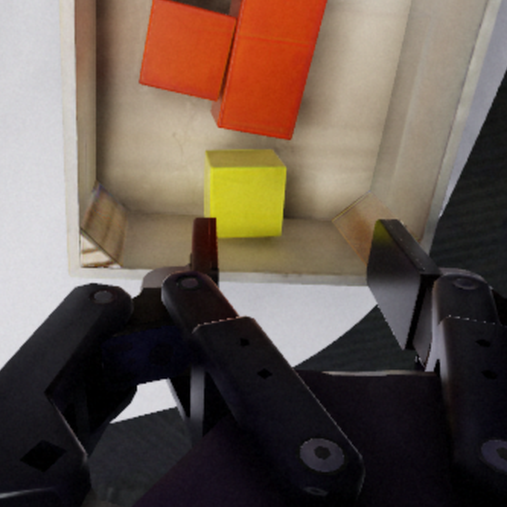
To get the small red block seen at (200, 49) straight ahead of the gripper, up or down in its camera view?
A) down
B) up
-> B) up
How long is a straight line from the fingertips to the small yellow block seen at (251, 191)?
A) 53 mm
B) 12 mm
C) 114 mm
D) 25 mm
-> A) 53 mm
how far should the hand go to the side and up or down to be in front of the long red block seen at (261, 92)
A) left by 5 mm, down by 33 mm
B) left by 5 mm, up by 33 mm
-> B) left by 5 mm, up by 33 mm
